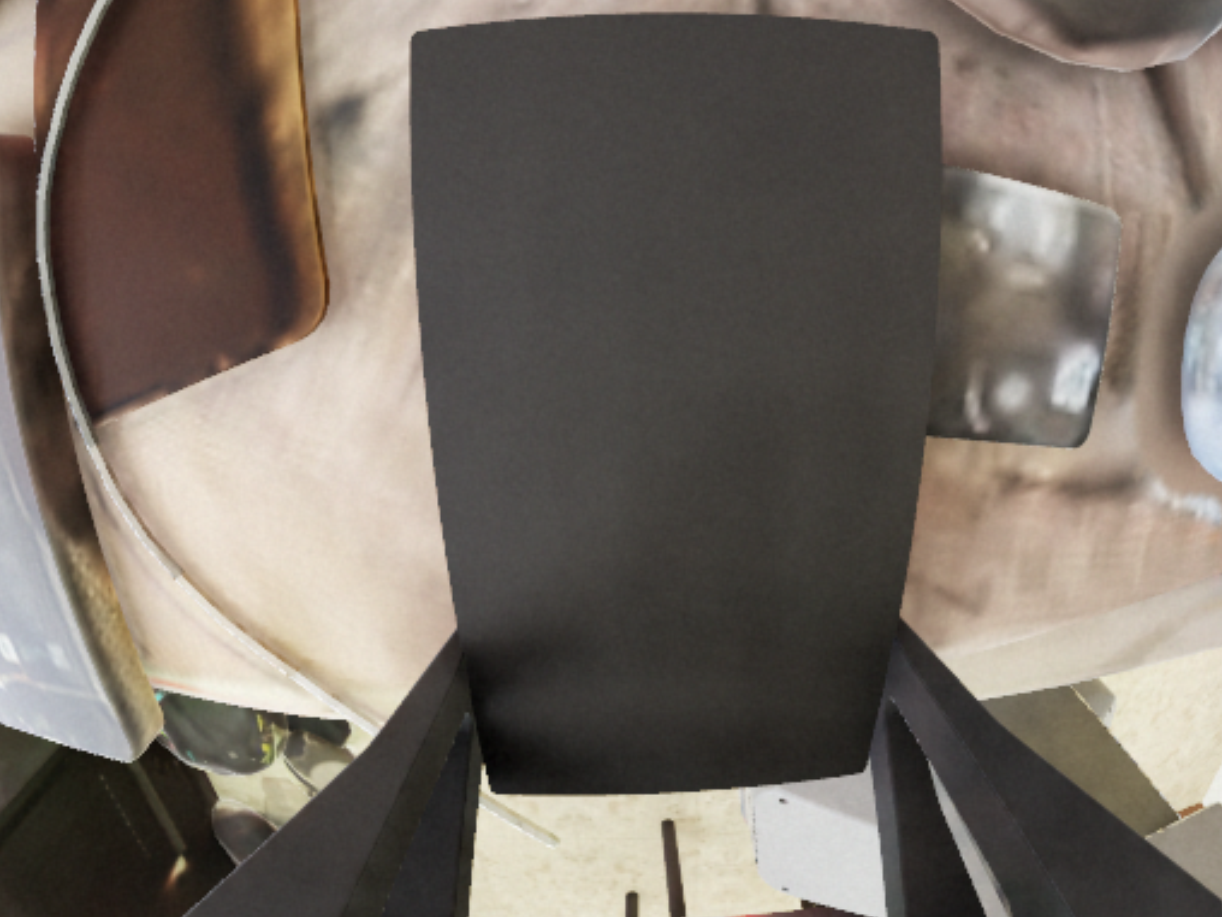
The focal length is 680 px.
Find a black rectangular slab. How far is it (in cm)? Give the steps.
Location: (595, 492)
Opposite edges: (426, 410), (930, 394)
Apparent span = √((930 - 426)² + (410 - 394)²) = 504 px
Actual span ≈ 7.1 cm
Distance from the camera = focal length × actual span / apparent span = 680 × 7.1 / 504 = 9.6 cm
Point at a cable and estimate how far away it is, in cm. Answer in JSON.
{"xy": [200, 600], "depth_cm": 12.6}
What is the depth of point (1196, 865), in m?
0.272
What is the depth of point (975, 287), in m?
0.103
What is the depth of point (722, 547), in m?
0.096
